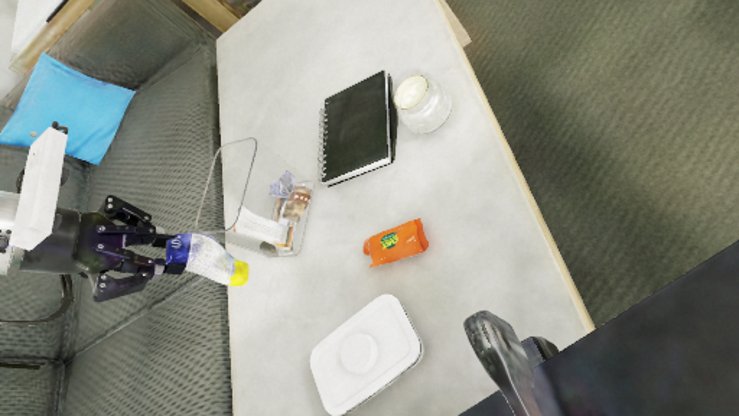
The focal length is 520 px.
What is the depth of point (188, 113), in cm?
143.4
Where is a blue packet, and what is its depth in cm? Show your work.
Location: (221, 263)
Edges: (166, 241), (249, 271)
Apparent size = sqrt((249 - 166)**2 + (271 - 241)**2) = 88 px
Physical size ~ 11.3 cm
Depth = focal length * physical size / apparent size = 520 * 11.3 / 88 = 66.8 cm
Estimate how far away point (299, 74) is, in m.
1.081
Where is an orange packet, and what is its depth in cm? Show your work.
Location: (399, 240)
Edges: (389, 228), (400, 259)
Apparent size = sqrt((400 - 389)**2 + (259 - 228)**2) = 33 px
Physical size ~ 4.8 cm
Depth = focal length * physical size / apparent size = 520 * 4.8 / 33 = 75.6 cm
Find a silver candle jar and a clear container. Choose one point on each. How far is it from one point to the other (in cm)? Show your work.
Silver candle jar: at (432, 100), depth ~ 77.4 cm
Clear container: at (272, 231), depth ~ 81.9 cm
Offset across the image ~ 31.5 cm
Depth offset = 81.9 - 77.4 = 4.5 cm
Total distance = sqrt(offset across the image**2 + depth offset**2) = sqrt(31.5**2 + 4.5**2) = 31.8 cm
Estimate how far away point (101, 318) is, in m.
1.305
